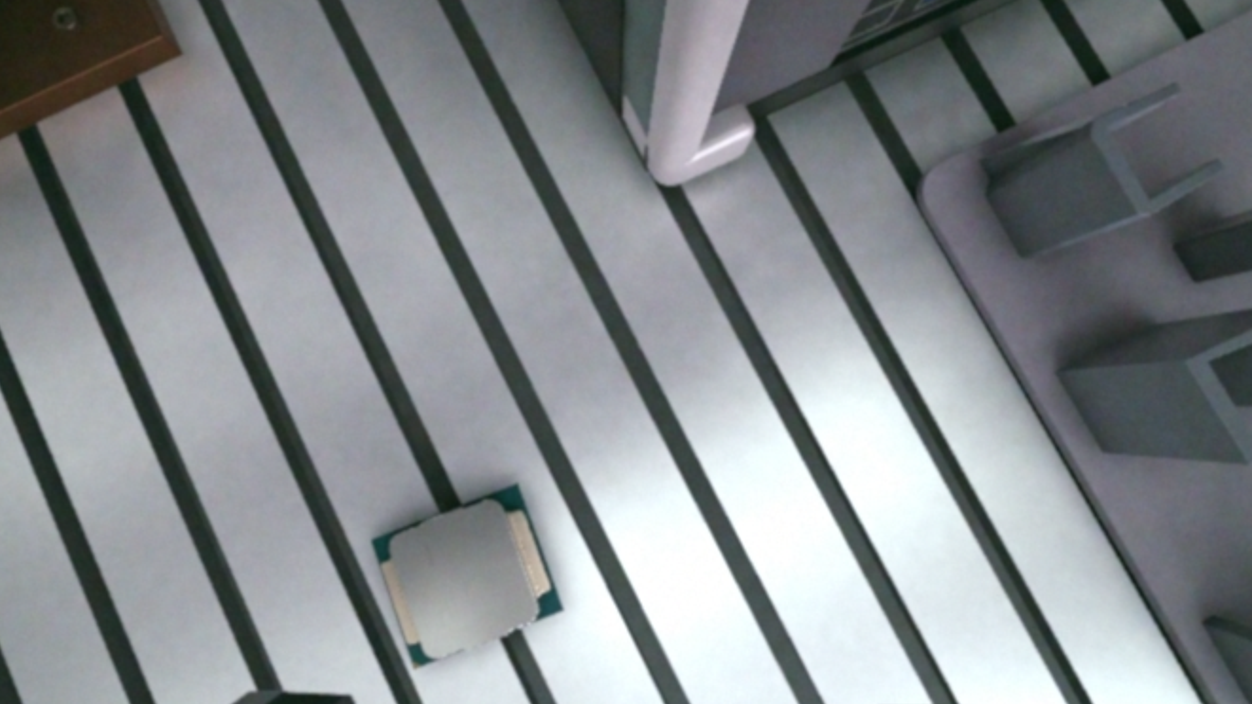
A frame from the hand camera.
- How wide is the cpu, so I know how far to open the claw, in mm?
- 53 millimeters.
- what depth is the cpu at
[mm]
- 167 millimeters.
